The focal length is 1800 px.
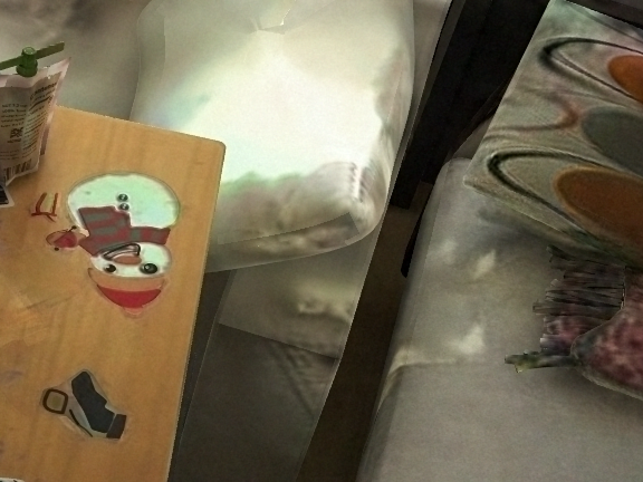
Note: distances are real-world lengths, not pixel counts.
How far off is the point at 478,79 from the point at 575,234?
0.472 metres

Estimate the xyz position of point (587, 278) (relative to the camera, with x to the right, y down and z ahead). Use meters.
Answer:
(0.335, 0.047, 2.274)

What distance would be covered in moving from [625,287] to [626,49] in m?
0.300

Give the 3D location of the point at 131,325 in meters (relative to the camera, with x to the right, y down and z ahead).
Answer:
(-0.150, 0.066, 1.419)

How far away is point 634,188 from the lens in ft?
7.267

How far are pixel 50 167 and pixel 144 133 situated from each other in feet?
0.312

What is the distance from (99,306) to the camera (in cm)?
142.5

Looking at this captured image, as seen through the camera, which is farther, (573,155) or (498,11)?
(498,11)

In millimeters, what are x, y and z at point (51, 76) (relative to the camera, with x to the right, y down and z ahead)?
(-216, -132, 1443)

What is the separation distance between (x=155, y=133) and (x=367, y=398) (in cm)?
112.2

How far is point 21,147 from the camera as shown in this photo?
1.465 metres

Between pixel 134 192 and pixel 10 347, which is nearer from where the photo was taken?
pixel 10 347

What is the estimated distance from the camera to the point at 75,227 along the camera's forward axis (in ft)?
4.833

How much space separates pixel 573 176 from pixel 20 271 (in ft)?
3.216

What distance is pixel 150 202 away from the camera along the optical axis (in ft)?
4.951

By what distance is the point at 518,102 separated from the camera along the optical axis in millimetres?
2285

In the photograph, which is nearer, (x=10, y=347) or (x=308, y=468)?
(x=10, y=347)

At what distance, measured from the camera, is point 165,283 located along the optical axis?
1455mm

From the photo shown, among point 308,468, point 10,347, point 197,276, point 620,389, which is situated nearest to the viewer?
point 10,347

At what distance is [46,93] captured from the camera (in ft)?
4.758

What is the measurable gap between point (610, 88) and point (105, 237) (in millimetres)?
963

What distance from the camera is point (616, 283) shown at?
2.266 metres

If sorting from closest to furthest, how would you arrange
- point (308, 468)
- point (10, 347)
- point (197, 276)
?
point (10, 347)
point (197, 276)
point (308, 468)
